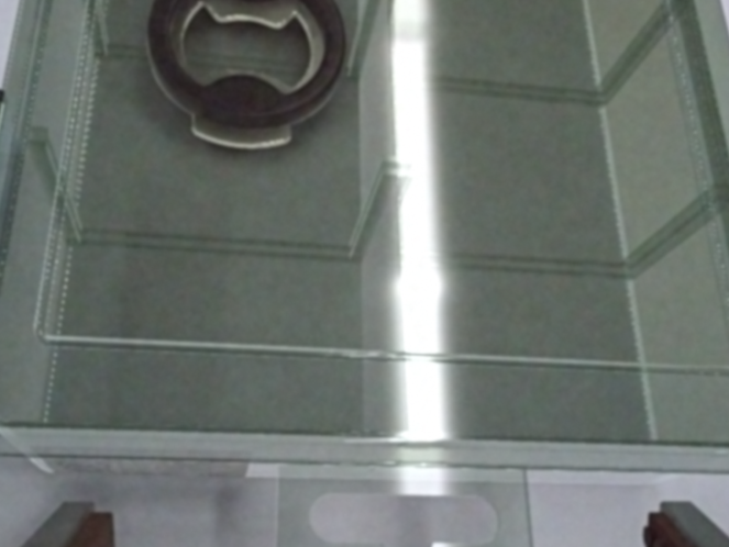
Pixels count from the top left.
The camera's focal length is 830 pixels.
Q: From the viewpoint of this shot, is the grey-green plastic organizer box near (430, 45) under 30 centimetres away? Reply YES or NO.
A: YES.
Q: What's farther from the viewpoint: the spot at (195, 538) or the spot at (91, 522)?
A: spot at (195, 538)
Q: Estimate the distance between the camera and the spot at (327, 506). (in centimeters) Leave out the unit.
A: 16
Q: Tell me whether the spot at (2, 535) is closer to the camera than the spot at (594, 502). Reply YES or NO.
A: YES.
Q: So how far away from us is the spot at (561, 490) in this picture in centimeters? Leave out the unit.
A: 17
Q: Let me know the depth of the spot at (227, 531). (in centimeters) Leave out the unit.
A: 16
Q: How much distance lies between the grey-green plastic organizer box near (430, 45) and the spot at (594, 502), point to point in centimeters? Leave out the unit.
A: 10
